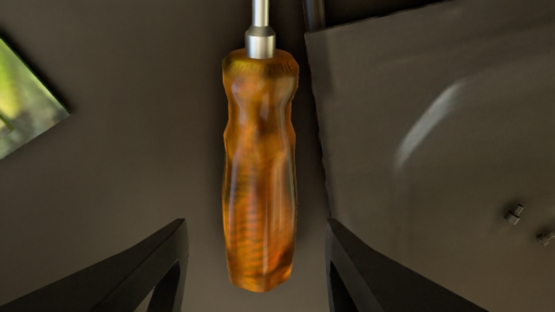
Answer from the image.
The orange handled screwdriver seen at (274, 81) and the point at (374, 104) differ in depth, and the closer of them is the orange handled screwdriver seen at (274, 81).
The point at (205, 10) and the point at (245, 281) differ in depth, and the closer of them is the point at (205, 10).
The distance from the camera to the point at (250, 243) is 19.0 cm.
The depth at the point at (153, 137) is 19.1 cm.
The distance from the camera to the point at (529, 51) is 19.4 cm.
